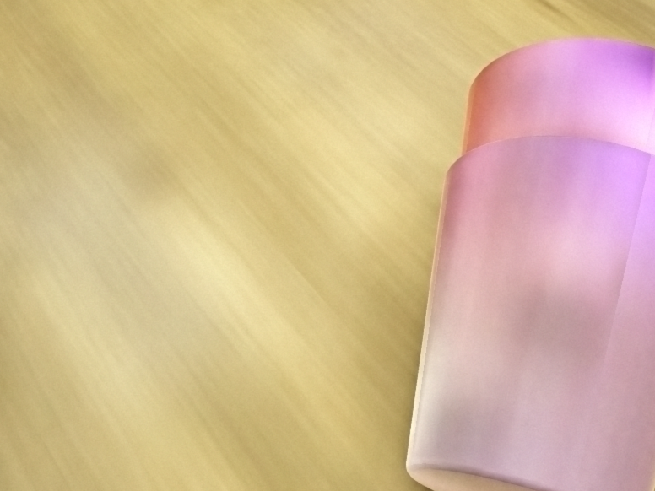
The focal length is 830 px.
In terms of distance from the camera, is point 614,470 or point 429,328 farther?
point 429,328

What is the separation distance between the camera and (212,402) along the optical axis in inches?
10.44

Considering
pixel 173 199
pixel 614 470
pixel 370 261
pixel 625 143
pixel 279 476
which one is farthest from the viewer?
pixel 173 199

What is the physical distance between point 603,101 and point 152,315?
0.160m

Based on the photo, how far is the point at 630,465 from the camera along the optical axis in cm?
18.9

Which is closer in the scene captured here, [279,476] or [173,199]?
[279,476]

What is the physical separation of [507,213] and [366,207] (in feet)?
0.308

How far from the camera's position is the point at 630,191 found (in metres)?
0.201

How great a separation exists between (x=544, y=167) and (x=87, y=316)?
0.542 ft

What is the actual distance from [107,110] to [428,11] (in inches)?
5.43

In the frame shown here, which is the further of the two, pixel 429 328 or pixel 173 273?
pixel 173 273

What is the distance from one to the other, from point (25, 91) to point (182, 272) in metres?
0.124

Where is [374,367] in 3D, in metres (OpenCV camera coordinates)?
(0.015, 0.038, 0.264)

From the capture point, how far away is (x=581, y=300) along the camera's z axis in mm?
194

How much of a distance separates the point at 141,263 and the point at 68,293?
0.028 meters

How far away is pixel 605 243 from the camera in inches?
7.78

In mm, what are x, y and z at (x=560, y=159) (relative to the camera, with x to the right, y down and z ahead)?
(57, -21, 206)

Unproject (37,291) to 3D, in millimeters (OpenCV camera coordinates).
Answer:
(-104, 17, 297)

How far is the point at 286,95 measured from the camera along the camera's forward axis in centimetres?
33.0

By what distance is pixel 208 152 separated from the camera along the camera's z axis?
0.320 metres

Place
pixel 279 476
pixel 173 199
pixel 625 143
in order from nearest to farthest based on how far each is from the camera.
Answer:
pixel 625 143, pixel 279 476, pixel 173 199

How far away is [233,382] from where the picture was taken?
26.8 centimetres

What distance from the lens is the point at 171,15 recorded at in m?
0.364
